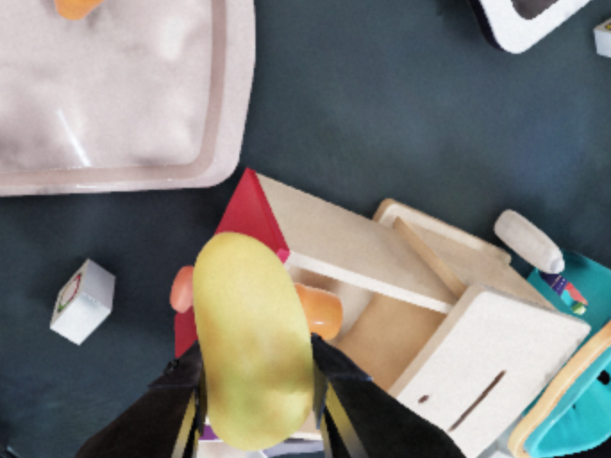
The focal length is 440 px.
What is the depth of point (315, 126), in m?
0.253
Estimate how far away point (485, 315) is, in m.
0.194
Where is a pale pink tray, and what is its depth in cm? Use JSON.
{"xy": [167, 102], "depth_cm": 23.0}
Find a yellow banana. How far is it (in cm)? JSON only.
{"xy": [249, 297], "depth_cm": 10.5}
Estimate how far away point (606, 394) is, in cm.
35.0
